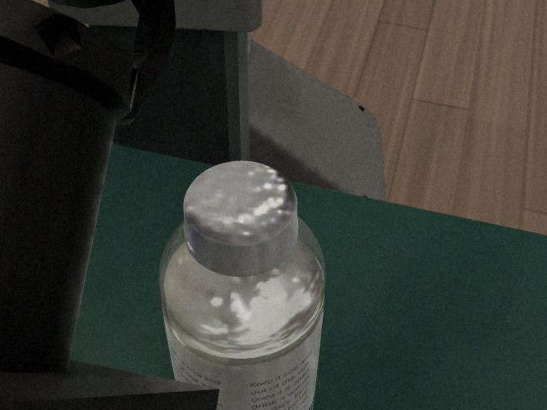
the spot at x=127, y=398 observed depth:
126 mm
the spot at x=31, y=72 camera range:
139 mm
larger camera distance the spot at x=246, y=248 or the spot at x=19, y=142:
The spot at x=246, y=248
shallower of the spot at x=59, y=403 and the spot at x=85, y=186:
The spot at x=59, y=403
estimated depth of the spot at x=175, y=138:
691 mm
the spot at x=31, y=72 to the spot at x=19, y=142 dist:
15 mm
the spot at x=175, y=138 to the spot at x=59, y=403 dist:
592 mm
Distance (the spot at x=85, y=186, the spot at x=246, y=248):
103 mm
